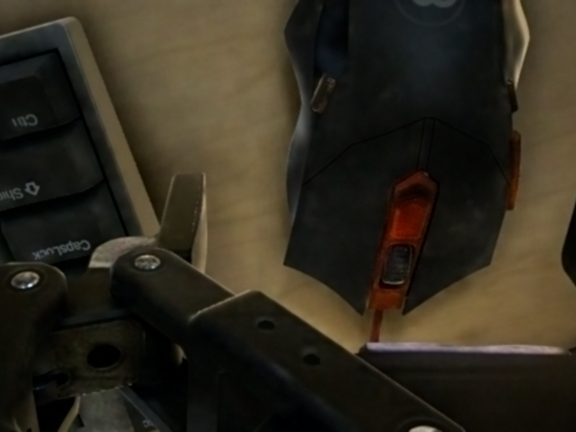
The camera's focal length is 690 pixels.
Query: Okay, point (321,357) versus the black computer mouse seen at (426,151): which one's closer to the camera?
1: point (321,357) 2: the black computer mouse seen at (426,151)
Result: 1: point (321,357)
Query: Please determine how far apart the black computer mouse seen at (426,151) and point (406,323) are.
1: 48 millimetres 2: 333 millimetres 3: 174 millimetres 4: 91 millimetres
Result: 4: 91 millimetres
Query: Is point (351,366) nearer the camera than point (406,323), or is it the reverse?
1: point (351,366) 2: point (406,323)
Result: 1: point (351,366)
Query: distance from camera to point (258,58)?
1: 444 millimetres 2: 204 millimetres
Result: 2: 204 millimetres
